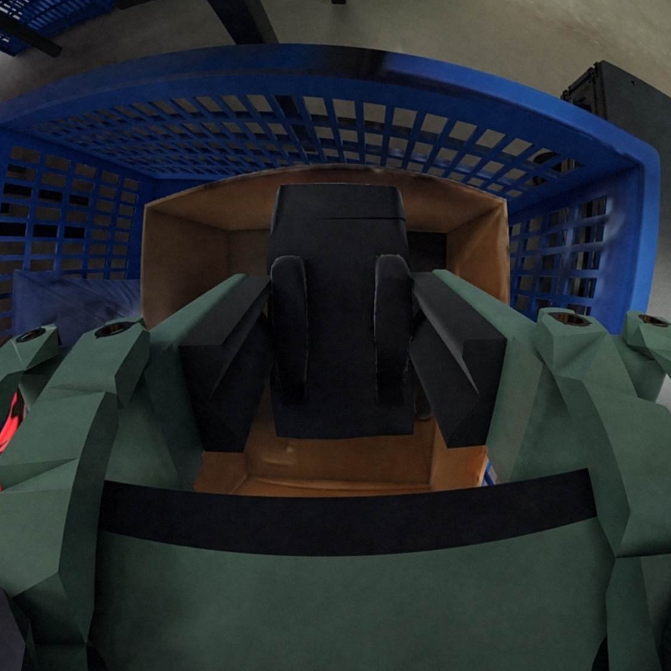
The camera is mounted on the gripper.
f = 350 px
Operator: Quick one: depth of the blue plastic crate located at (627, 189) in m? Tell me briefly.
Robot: 0.233 meters from the camera.
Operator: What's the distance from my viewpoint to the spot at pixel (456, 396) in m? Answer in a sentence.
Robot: It's about 0.062 meters away.
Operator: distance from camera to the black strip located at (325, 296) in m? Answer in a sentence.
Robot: The black strip located at (325, 296) sits about 0.099 meters away.
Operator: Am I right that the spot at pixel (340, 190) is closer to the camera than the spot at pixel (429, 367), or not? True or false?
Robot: False
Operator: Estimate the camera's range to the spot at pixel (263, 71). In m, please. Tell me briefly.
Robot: Roughly 0.238 meters from the viewpoint.
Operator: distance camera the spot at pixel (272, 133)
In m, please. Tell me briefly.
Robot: Depth: 0.401 meters.
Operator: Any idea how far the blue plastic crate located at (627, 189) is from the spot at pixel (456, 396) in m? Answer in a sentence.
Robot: My estimate is 0.339 meters.
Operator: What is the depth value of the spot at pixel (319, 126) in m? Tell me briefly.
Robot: 0.358 meters or so.
